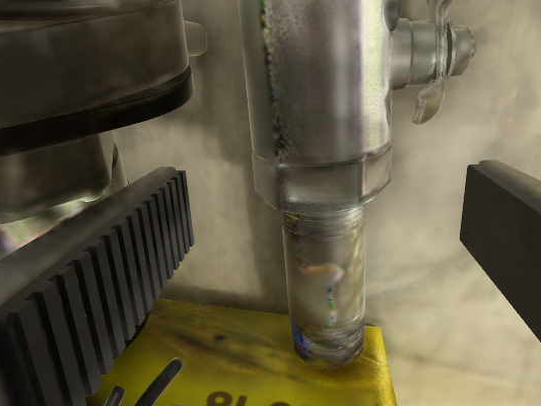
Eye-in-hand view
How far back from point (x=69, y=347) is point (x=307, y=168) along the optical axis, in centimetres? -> 5.9cm.
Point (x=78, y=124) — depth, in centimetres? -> 9.9cm.
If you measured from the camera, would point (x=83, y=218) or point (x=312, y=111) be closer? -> Point (x=83, y=218).
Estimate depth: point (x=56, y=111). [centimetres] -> 9.5cm.
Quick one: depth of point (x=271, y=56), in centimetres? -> 10.5cm.
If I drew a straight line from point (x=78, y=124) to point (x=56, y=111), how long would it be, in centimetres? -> 0.6cm.
